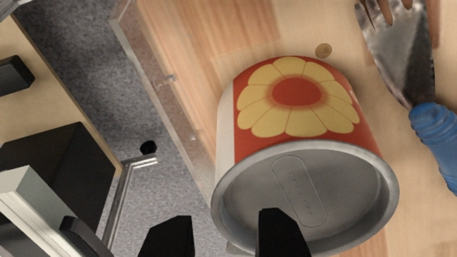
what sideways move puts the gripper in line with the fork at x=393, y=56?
Right by 6.9 centimetres.
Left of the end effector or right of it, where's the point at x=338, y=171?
Right.
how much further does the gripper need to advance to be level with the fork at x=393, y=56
6.4 centimetres.
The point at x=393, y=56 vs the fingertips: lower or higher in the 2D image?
Higher.
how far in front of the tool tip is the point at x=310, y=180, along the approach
1.8 centimetres.
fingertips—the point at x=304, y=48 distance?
8.2 centimetres.
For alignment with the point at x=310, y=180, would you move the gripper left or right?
Right.
